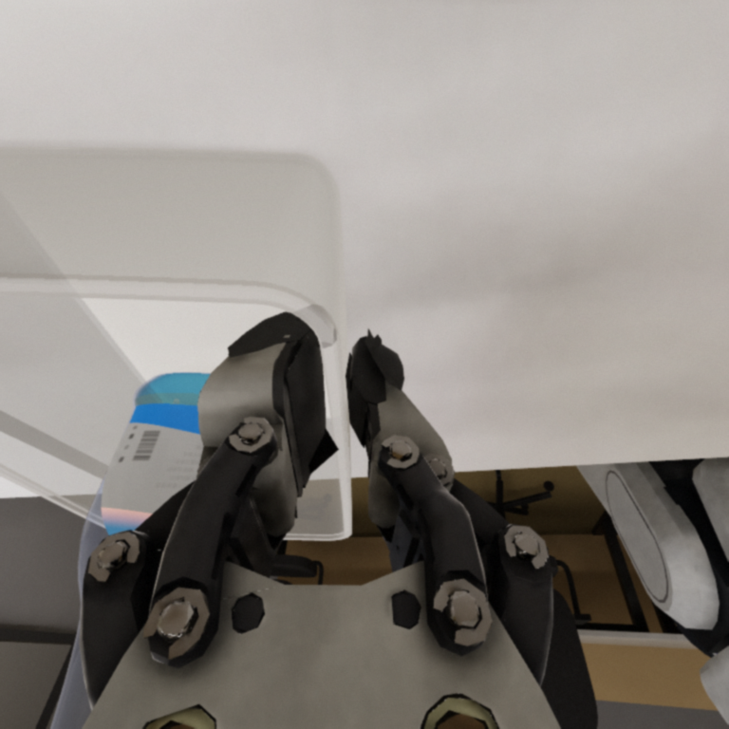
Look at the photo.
<question>The spot at pixel (722, 577) nearer to the lens than the spot at pixel (352, 308)? Yes or no?</question>
<answer>No.</answer>
<question>Tell me the distance between the camera and the spot at pixel (541, 377).</question>
<answer>Roughly 23.3cm.</answer>
<question>In this photo, does the spot at pixel (721, 63) lie less than 30cm from the point the shot was taken from? Yes or no?</question>
<answer>Yes.</answer>
<question>Let me know the depth of the spot at pixel (499, 215).</question>
<answer>The spot at pixel (499, 215) sits about 15.1cm away.</answer>
<question>How far into the scene is the spot at pixel (728, 382), counting from the camera?</question>
<answer>Around 22.6cm.</answer>
<question>How far back from the lens is the spot at pixel (24, 28)?</question>
<answer>11.3cm.</answer>
